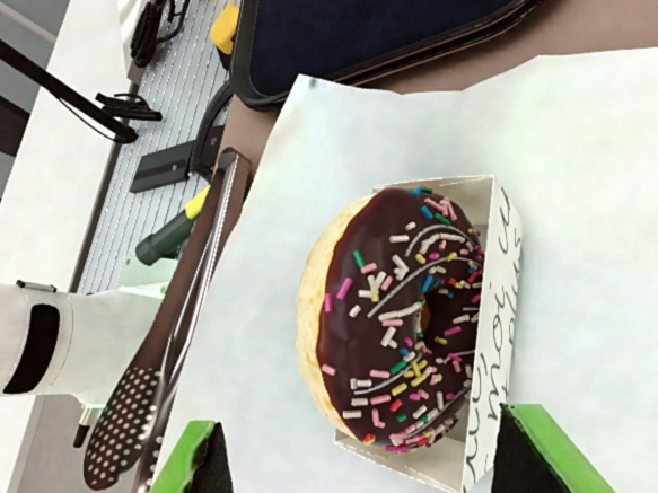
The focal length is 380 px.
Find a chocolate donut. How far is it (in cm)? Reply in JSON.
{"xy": [384, 386], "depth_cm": 11.2}
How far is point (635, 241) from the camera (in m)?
0.16
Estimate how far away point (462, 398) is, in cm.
14.5
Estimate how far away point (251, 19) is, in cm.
34.4
